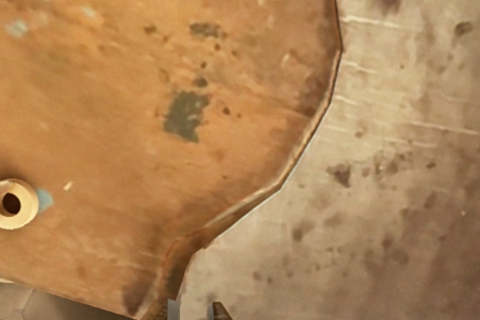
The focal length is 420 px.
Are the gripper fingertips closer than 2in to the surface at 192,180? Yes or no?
no
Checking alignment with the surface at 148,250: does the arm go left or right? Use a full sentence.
To grasp the surface at 148,250, the jaws have to slide left.
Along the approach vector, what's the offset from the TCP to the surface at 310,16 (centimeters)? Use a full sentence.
The approach-axis offset between the TCP and the surface at 310,16 is 16.3cm.
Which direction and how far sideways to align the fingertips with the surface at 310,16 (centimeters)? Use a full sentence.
Compared with the fingertips, the surface at 310,16 sits off to the side by 6.3cm right.
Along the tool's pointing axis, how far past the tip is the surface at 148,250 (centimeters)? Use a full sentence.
The forward offset of the surface at 148,250 from the gripper's fingertips along the approach axis is 8.4cm.
